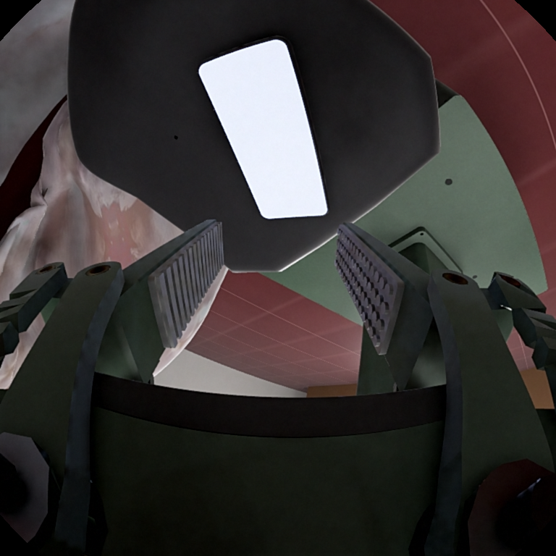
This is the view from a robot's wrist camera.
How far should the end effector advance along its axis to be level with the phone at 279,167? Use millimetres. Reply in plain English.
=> The remaining forward travel before the fingers are even with the phone at 279,167 is 96 mm.
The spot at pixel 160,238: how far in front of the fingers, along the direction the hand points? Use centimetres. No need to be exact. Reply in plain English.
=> Along where the gripper points, the separation between its tips and the spot at pixel 160,238 is 27 cm.
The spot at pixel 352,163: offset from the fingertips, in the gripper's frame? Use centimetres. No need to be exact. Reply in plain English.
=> The fingertips will meet the spot at pixel 352,163 after a gripper-frame move of 6 cm right, 4 cm up and 9 cm forward.
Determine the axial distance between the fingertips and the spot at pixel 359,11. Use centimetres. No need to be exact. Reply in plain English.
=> Ignoring sideways offset, the spot at pixel 359,11 is ahead of the fingertips along the approach axis by 3 cm.
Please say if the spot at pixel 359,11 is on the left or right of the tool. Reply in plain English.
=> To grasp the spot at pixel 359,11, the jaws have to slide right.
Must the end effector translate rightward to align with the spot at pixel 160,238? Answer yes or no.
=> No
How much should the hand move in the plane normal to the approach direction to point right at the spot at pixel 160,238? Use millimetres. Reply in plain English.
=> The in-plane displacement from the gripper axis to the spot at pixel 160,238 amounts to 212 mm left and 65 mm down.
